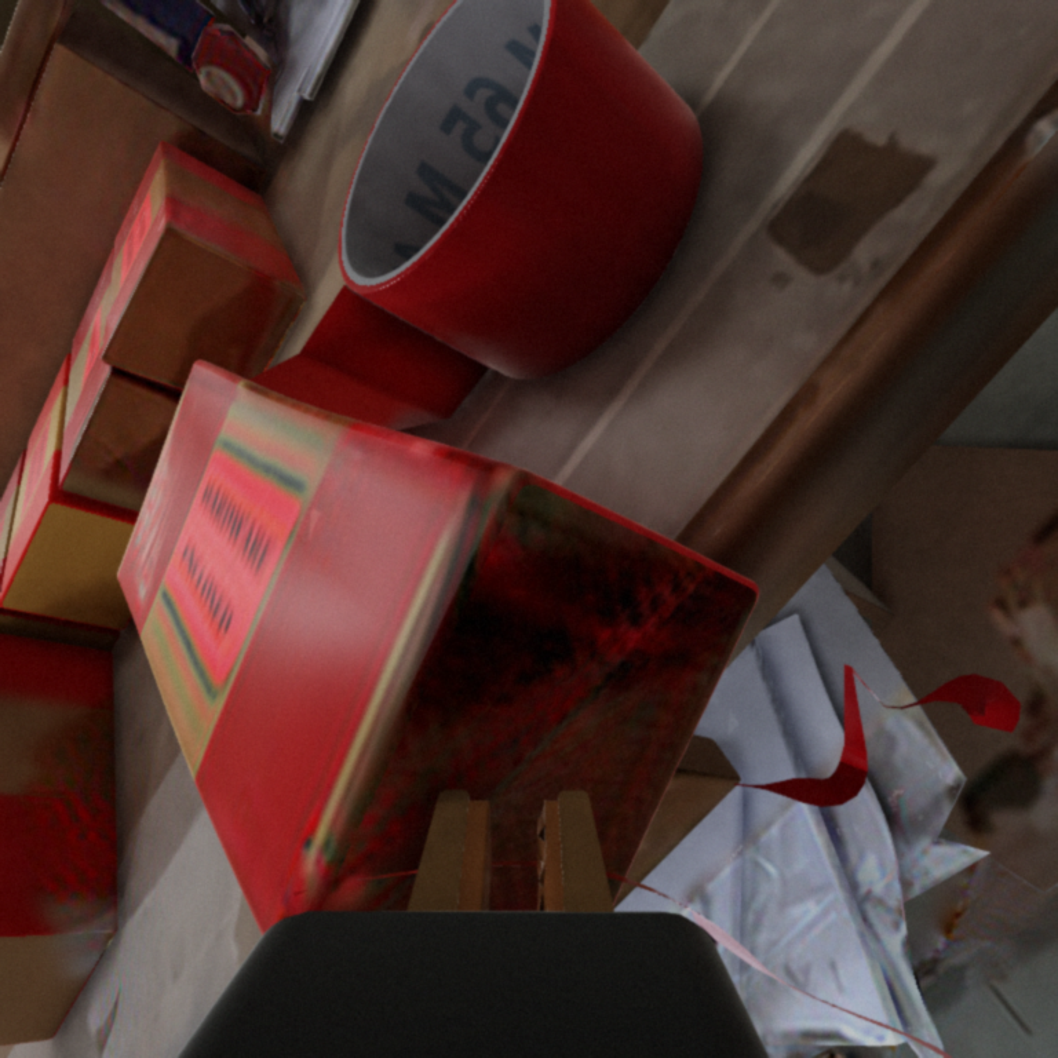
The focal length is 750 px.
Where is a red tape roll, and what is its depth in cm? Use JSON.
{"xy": [522, 226], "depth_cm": 16.7}
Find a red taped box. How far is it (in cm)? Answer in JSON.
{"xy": [200, 285], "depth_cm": 36.1}
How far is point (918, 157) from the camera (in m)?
0.144
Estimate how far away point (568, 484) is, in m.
0.192
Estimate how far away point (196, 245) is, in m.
0.349
